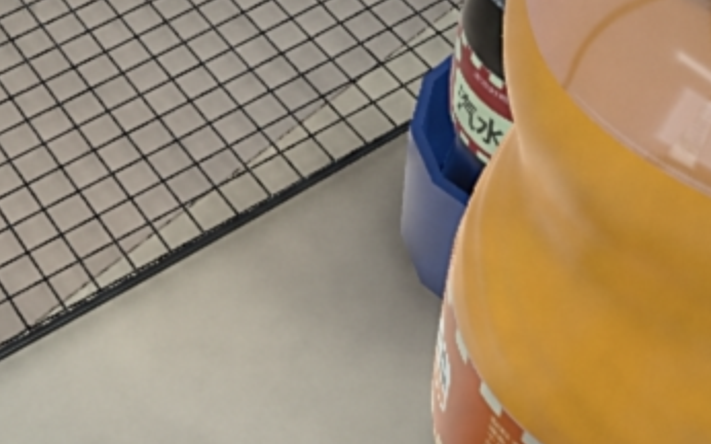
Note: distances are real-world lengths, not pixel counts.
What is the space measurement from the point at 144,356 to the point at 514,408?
23.6cm

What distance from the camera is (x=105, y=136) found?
0.42m

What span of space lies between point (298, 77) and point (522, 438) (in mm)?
295

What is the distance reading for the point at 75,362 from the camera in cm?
37.0

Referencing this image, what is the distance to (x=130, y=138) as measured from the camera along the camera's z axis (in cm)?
41.8

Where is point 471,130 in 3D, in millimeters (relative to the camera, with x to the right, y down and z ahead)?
(30, -24, 329)

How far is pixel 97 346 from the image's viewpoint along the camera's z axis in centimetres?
37.3

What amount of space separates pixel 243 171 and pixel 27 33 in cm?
10.4

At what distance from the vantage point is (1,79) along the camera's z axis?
436 millimetres

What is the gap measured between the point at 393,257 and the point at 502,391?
9.53 inches

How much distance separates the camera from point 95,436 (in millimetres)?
356

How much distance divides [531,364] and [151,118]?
30.1 cm

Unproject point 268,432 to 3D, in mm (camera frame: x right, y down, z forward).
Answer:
(-25, 61, 358)

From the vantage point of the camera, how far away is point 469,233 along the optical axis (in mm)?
156

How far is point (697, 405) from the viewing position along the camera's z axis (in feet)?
0.44

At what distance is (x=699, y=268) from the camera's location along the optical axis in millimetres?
113

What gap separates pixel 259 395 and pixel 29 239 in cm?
9.5

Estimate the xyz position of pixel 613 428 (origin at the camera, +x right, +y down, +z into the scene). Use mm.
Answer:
(29, 23, 141)
